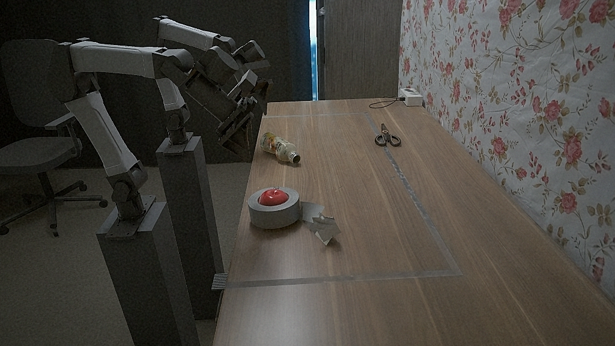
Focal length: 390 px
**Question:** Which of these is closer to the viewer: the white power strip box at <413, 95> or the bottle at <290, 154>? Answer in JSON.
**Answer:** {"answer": "bottle"}

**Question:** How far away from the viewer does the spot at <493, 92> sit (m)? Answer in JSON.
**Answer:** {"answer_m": 1.2}

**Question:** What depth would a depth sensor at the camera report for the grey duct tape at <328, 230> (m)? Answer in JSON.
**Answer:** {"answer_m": 0.9}

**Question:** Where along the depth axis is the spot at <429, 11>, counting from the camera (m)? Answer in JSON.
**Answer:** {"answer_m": 1.6}

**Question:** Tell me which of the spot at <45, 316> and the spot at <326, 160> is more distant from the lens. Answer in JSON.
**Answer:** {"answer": "spot at <45, 316>"}

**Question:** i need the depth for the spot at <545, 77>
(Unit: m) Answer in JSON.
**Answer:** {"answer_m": 0.9}

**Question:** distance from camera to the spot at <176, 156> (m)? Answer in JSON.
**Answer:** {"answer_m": 1.4}

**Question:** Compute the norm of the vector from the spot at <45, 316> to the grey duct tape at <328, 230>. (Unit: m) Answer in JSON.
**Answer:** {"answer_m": 1.7}

